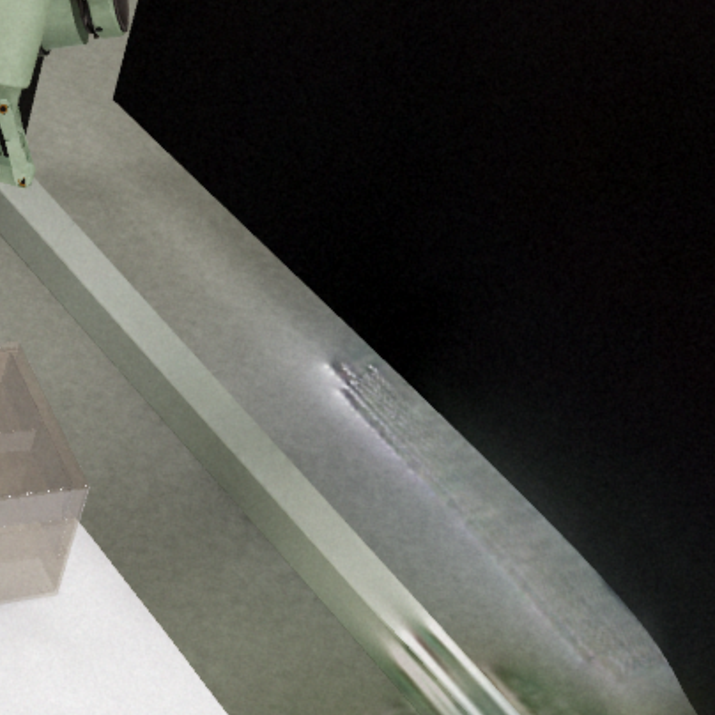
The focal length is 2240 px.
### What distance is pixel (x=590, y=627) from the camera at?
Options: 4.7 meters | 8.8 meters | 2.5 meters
2.5 meters

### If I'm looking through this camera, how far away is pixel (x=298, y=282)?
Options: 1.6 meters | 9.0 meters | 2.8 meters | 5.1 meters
2.8 meters

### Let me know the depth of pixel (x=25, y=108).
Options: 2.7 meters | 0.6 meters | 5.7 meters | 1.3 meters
2.7 meters

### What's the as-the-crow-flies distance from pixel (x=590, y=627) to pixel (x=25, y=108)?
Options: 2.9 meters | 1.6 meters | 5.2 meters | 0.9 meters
0.9 meters

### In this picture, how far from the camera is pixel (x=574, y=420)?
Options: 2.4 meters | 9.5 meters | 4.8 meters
2.4 meters

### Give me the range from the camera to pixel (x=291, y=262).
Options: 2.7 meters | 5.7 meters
2.7 meters

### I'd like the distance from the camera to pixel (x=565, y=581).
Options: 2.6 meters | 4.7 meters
2.6 meters

